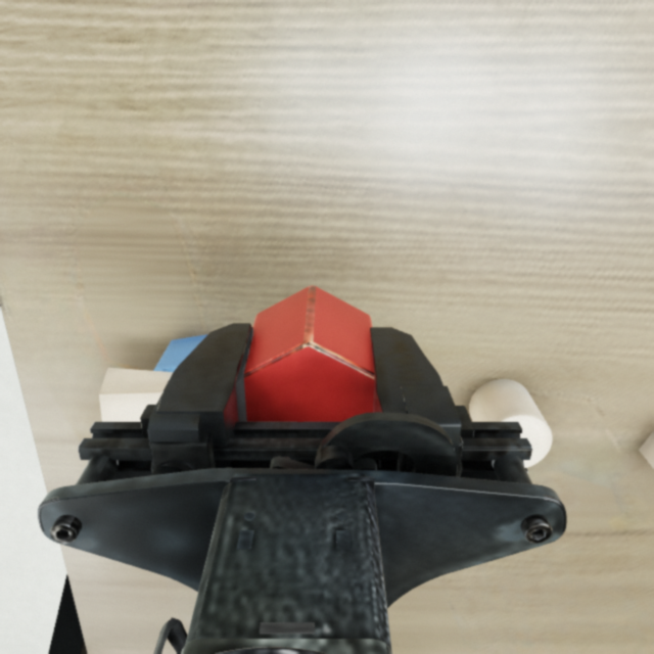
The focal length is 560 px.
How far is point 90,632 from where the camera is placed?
338 millimetres

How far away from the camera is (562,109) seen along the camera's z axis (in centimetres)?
21.1

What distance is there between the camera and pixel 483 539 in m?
0.11

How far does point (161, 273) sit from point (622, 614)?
0.32 meters

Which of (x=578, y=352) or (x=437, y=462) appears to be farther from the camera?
(x=578, y=352)

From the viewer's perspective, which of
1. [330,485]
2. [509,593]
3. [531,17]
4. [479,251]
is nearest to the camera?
[330,485]

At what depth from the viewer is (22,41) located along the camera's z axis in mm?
203

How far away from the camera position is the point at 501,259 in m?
0.24

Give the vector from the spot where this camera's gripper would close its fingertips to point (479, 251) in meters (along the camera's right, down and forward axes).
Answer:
(0.069, -0.042, 0.067)

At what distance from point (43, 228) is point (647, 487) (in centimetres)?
31.5

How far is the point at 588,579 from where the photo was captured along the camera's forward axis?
0.32 metres

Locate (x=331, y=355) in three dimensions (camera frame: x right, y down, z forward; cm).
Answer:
(0.1, 0.7, 13.6)

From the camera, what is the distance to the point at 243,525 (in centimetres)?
9.3

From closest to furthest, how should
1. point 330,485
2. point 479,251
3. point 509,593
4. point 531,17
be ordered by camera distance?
point 330,485, point 531,17, point 479,251, point 509,593

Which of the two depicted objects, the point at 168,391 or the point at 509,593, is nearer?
the point at 168,391

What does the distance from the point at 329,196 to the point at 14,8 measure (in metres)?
0.13

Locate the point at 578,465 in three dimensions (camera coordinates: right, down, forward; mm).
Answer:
(128, 70, 282)

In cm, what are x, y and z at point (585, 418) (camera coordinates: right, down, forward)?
(12.5, 4.4, 27.0)

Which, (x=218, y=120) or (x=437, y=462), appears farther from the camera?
(x=218, y=120)

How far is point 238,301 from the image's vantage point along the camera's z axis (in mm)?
245

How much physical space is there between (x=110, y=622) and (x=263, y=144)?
295mm

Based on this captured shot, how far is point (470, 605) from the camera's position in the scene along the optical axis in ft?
1.07

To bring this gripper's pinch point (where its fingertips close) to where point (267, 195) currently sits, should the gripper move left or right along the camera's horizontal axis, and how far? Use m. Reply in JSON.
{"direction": "left", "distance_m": 0.020}

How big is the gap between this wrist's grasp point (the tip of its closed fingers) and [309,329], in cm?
2.8

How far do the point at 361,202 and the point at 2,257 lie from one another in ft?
0.51

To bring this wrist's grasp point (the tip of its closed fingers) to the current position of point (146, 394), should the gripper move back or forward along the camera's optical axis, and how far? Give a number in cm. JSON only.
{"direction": "forward", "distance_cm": 4.5}

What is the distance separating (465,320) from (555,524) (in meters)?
0.15
